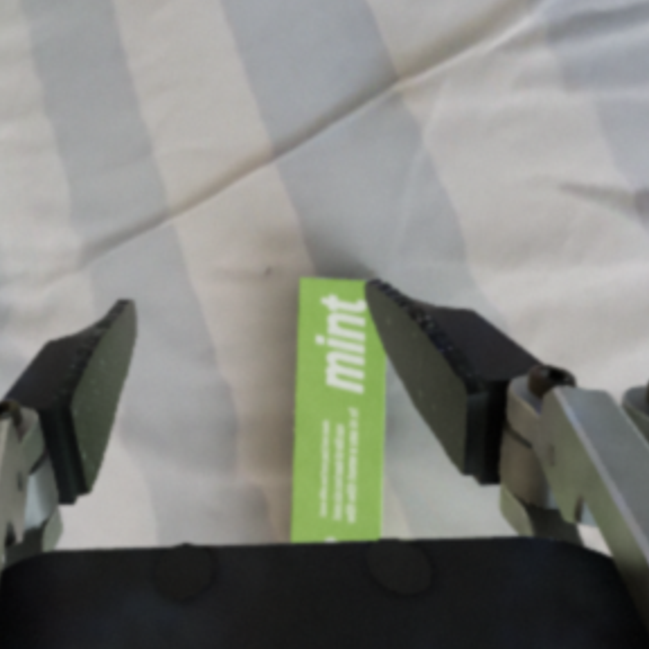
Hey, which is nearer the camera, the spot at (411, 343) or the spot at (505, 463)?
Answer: the spot at (505, 463)
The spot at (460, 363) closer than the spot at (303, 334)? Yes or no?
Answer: yes
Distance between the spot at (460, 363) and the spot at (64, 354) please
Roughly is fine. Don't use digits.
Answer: three inches
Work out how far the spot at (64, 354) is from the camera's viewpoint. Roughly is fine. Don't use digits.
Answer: three inches
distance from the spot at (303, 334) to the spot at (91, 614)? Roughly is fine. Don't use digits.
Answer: six inches
